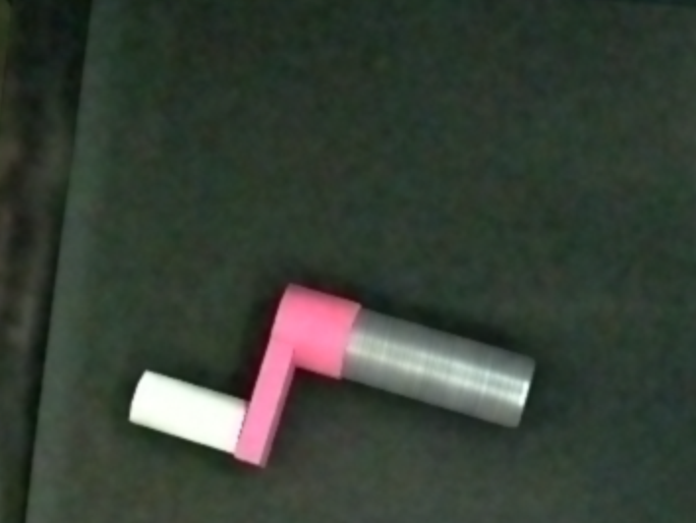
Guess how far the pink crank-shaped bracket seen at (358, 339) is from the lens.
40.1 cm.

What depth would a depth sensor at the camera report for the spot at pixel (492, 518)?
40.9 cm.

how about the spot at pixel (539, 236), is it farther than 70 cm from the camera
Nope.

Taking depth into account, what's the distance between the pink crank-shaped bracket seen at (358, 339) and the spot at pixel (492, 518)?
5.9 cm.

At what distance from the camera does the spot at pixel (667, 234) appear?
42.6 cm.

